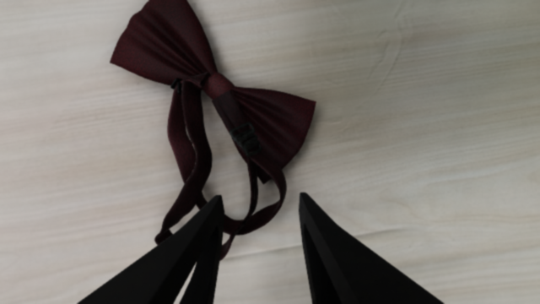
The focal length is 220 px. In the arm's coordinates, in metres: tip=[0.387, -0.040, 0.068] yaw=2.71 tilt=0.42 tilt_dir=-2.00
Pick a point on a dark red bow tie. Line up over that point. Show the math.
Dark red bow tie: at (154, 31)
Going straight down, the gripper lands at: (262, 183)
Offset right in the picture ≈ -0.057 m
Offset up in the picture ≈ 0.094 m
Picture right, in the arm's axes = (cos(yaw), sin(yaw)) = (cos(2.71), sin(2.71)) = (-0.908, 0.418)
Picture up, in the arm's axes = (-sin(yaw), cos(yaw)) = (-0.418, -0.908)
Move = offset right × picture right + offset up × picture up = -0.057 × (-0.908, 0.418) + 0.094 × (-0.418, -0.908) = (0.012, -0.109) m
Target = tip + move = (0.387, -0.040) + (0.012, -0.109) = (0.399, -0.149) m
Distance to move = √(0.012² + (-0.109)²) = 0.110 m
Lined up before moving (within 0.02 m)? 0.110 ≥ 0.02, so no
